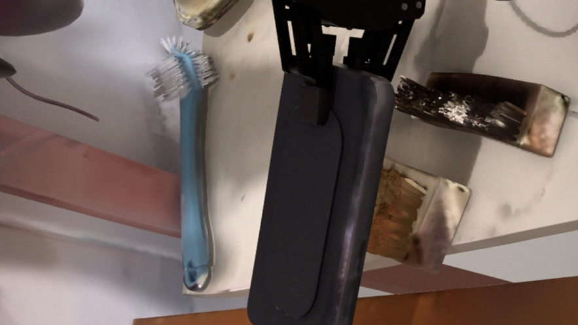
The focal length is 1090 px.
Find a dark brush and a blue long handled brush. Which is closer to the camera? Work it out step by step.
Dark brush: pixel (471, 104), depth ≈ 60.8 cm
Blue long handled brush: pixel (188, 70), depth ≈ 91.4 cm
Compare the depths: 60.8 < 91.4
Closer: dark brush
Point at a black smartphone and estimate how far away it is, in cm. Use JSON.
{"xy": [308, 313], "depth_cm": 59.9}
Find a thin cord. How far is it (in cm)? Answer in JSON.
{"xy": [74, 108], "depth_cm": 83.6}
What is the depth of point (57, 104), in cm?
82.3
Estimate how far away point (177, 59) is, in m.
0.92
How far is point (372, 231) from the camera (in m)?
0.63
